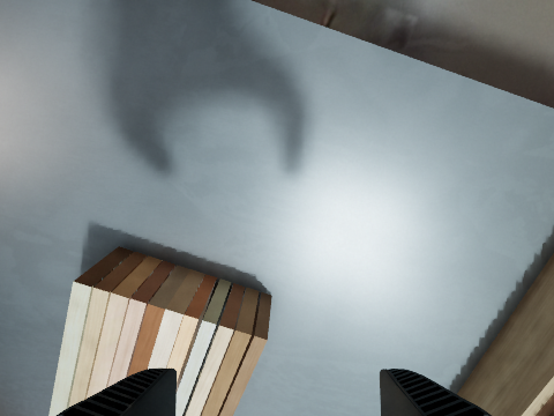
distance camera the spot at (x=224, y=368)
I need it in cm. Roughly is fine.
Roughly 25 cm.
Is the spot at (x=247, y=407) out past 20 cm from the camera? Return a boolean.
True
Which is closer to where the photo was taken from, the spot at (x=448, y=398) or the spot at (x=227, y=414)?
I'd say the spot at (x=448, y=398).
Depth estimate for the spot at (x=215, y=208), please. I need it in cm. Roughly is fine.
Maybe 27 cm.
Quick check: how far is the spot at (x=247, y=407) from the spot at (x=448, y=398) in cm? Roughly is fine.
33 cm or so.
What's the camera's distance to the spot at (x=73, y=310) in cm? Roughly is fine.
Its depth is about 24 cm.
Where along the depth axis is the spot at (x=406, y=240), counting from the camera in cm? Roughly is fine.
Roughly 27 cm.
